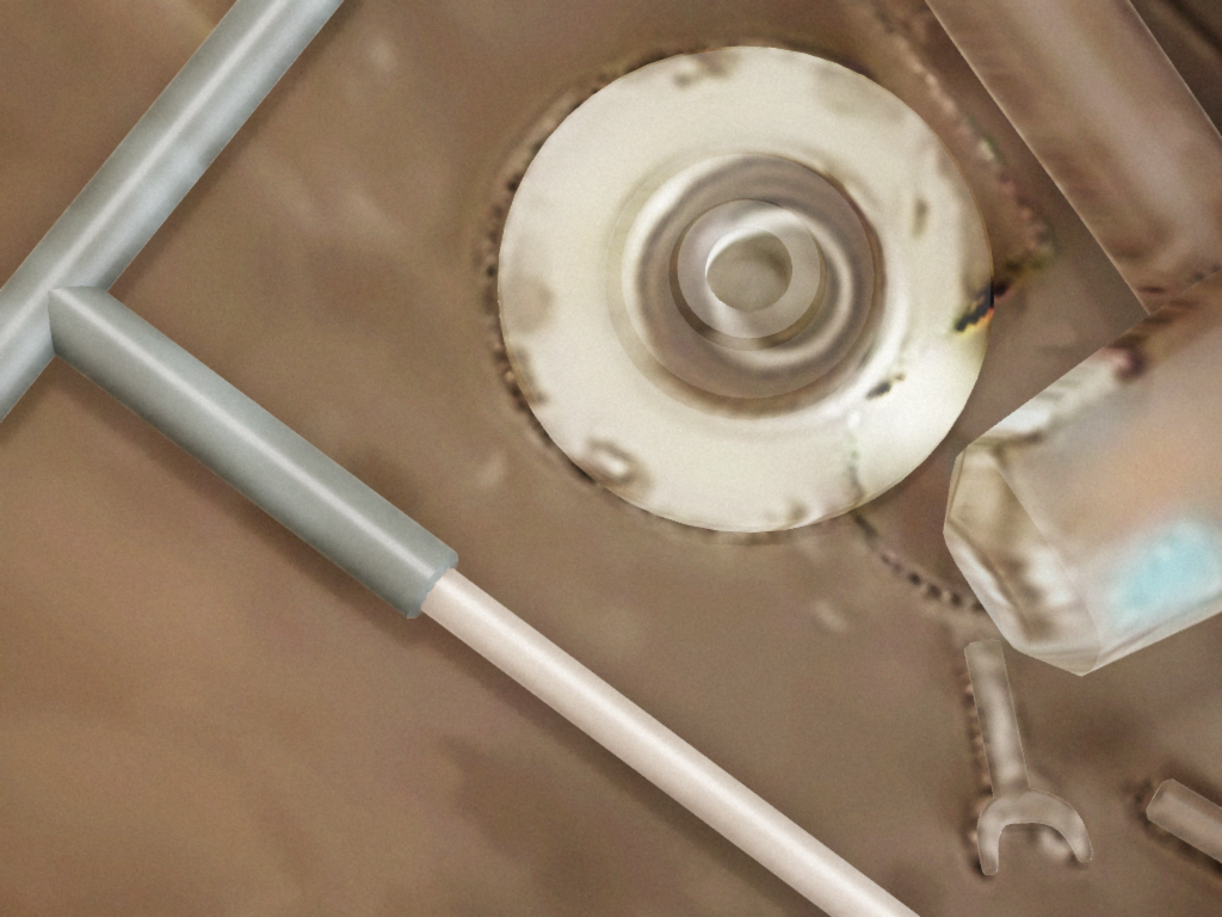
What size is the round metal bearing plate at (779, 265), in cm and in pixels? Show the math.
Physical span: about 6.3 cm
Edges: (497, 289), (994, 289)
Span in the image = 994 - 497 = 497 px
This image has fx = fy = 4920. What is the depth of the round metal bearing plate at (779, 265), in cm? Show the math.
Depth = focal length * physical span / span in the image = 4920 * 6.3 / 497 = 62.4 cm
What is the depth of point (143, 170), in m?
0.620
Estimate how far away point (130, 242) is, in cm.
62.0
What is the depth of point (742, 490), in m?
0.618
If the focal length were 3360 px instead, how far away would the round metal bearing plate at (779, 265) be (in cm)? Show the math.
Depth = focal length * physical span / span in the image = 3360 * 6.3 / 497 = 42.6 cm
